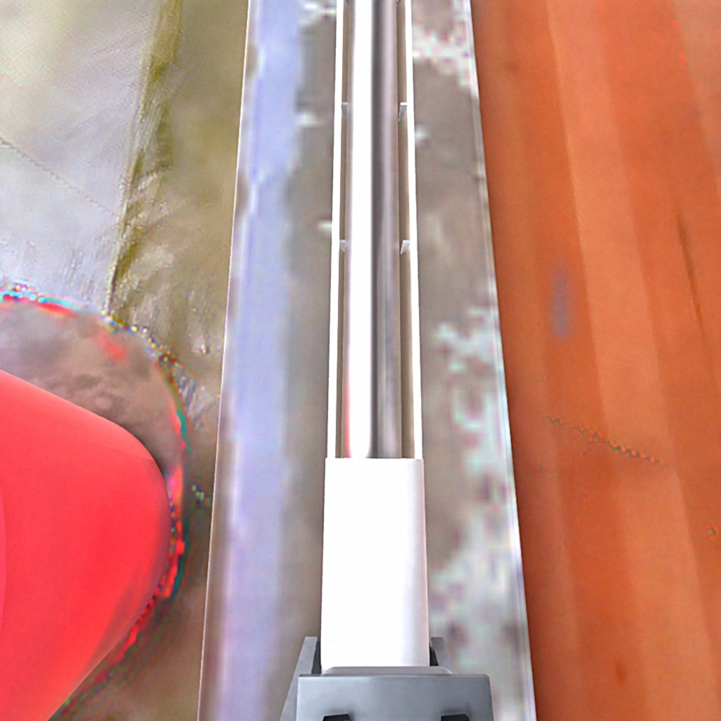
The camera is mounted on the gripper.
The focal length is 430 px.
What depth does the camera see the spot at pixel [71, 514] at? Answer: Roughly 21.5 cm from the viewpoint.
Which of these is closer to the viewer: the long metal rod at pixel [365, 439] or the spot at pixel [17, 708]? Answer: Closer: the long metal rod at pixel [365, 439]
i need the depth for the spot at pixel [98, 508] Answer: That's 24.4 cm.
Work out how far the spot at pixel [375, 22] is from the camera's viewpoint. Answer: The spot at pixel [375, 22] sits about 18.3 cm away.
